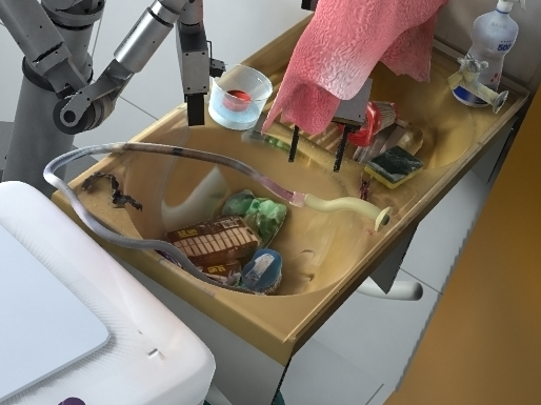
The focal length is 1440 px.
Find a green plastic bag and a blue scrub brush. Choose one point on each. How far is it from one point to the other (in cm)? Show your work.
Green plastic bag: at (273, 213), depth ≈ 264.1 cm
Blue scrub brush: at (259, 279), depth ≈ 252.2 cm
Offset across the image ≈ 10.9 cm
Depth offset = 264.1 − 252.2 = 11.9 cm
Total distance = √(offset across the image² + depth offset²) = √(10.9² + 11.9²) = 16.1 cm
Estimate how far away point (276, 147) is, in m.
2.65
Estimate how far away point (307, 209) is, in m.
2.64
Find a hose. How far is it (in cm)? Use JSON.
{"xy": [157, 244], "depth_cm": 229.5}
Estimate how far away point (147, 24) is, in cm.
228.8
